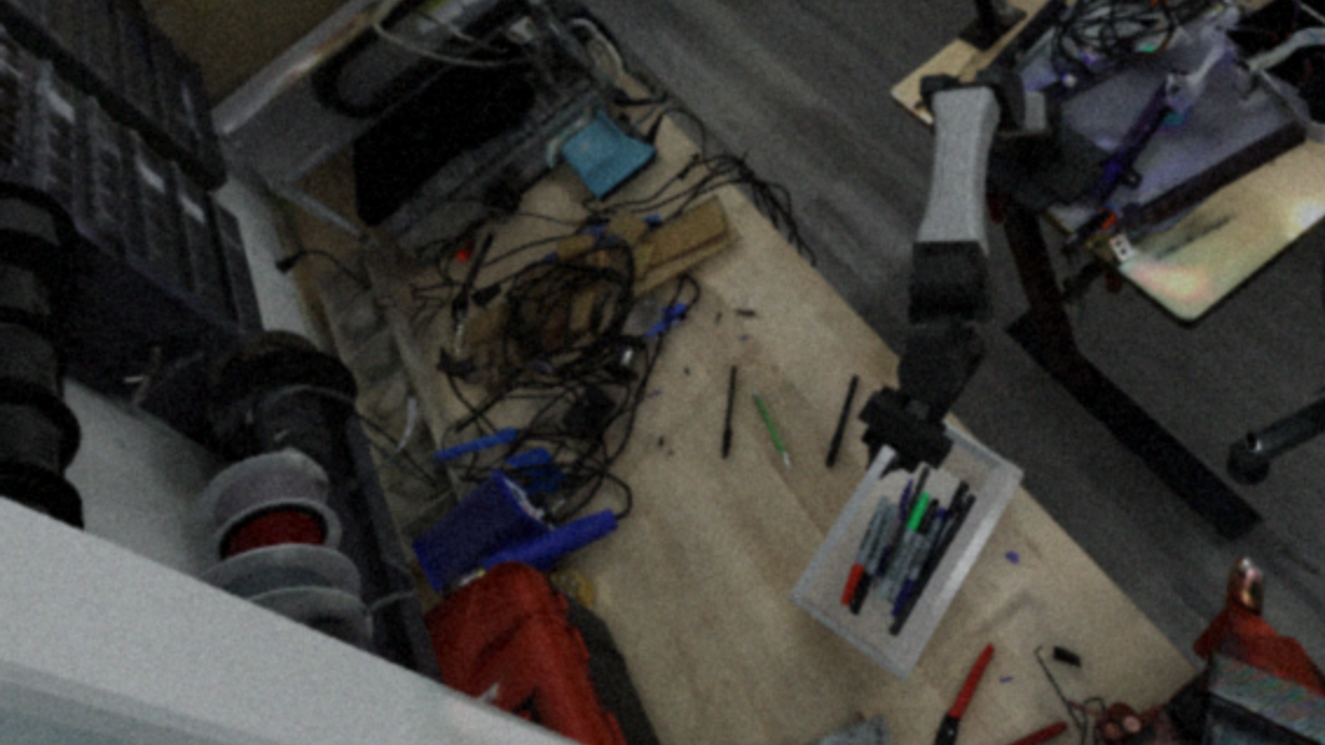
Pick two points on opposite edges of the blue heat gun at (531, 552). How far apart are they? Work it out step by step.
True size ≈ 25.7 cm
Opposite edges: (438, 590), (624, 516)
Size in pixels = √((624 - 438)² + (590 - 516)²) = 200 px
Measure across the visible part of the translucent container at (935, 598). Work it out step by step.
True size ≈ 14.4 cm
Opposite edges: (847, 502), (963, 576)
Size in pixels = √((963 - 847)² + (576 - 502)²) = 138 px
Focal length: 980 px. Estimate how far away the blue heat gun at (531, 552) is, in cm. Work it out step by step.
Distance = focal length · true size / size in pixels = 980 · 25.7 / 200 = 125.9 cm
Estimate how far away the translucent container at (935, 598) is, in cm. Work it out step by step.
Distance = focal length · true size / size in pixels = 980 · 14.4 / 138 = 102.3 cm
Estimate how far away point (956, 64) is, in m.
1.67
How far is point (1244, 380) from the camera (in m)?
2.10
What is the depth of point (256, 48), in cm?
218.3
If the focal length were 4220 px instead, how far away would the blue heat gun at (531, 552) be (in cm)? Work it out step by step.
Distance = focal length · true size / size in pixels = 4220 · 25.7 / 200 = 542.3 cm
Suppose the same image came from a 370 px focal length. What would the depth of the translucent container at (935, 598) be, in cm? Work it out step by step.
Distance = focal length · true size / size in pixels = 370 · 14.4 / 138 = 38.6 cm
